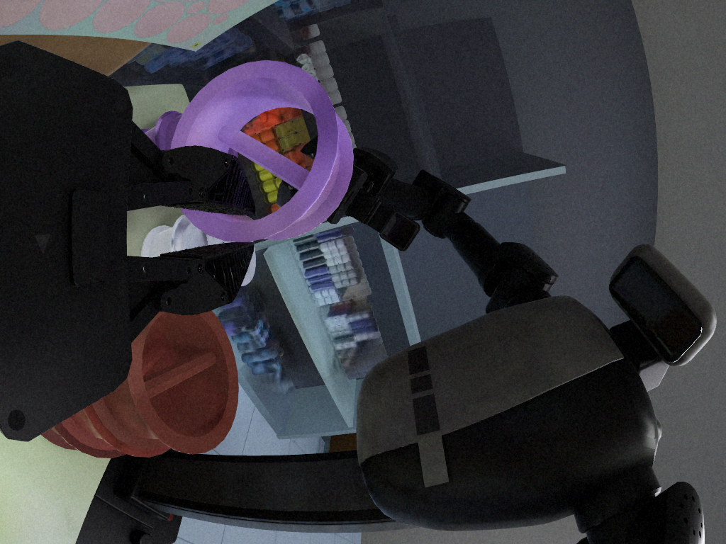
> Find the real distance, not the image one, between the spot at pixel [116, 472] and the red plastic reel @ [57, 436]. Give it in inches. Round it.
23 in
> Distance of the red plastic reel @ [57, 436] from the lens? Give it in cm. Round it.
18 cm
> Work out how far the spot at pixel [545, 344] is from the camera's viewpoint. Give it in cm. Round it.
31 cm
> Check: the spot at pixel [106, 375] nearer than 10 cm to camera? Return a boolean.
true
